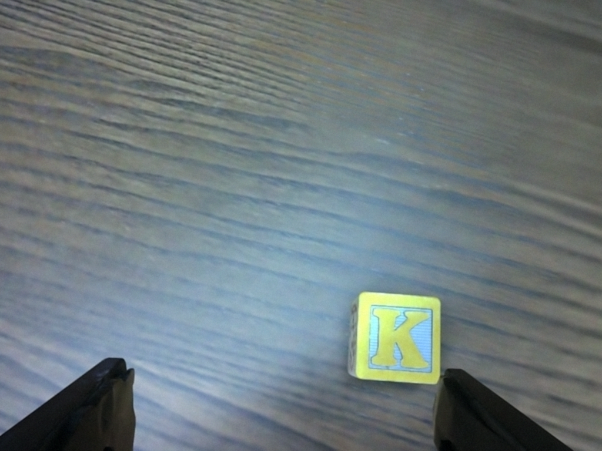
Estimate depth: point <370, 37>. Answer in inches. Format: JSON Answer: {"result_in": 9.7}
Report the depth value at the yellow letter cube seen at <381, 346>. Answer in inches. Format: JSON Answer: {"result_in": 7.2}
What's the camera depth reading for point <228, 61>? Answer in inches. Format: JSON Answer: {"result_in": 9.6}
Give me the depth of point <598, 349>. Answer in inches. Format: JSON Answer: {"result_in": 8.4}
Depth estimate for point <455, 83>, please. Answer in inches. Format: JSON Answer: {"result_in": 9.5}
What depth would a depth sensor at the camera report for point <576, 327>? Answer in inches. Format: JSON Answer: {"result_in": 8.5}
